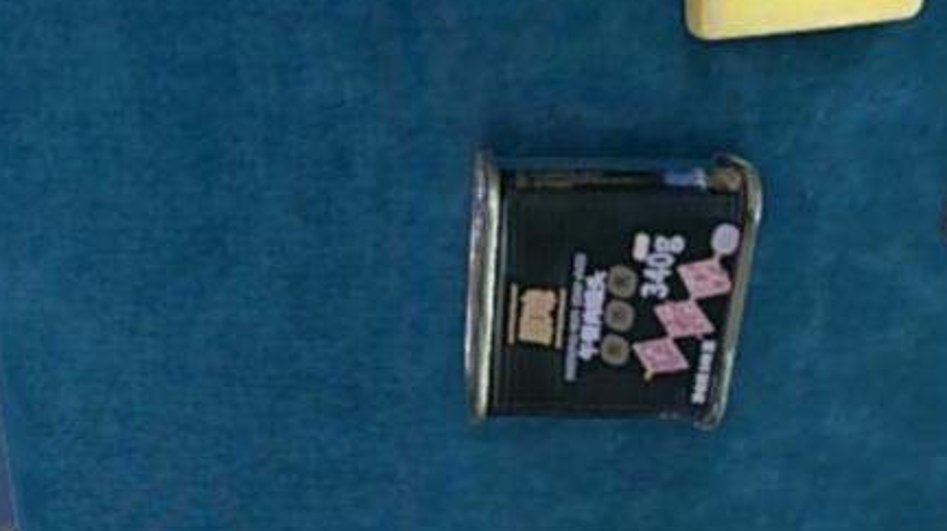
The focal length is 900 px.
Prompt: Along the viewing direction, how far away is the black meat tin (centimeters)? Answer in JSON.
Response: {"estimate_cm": 31.6}

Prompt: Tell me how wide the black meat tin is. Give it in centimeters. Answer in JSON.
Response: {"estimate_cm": 9.7}

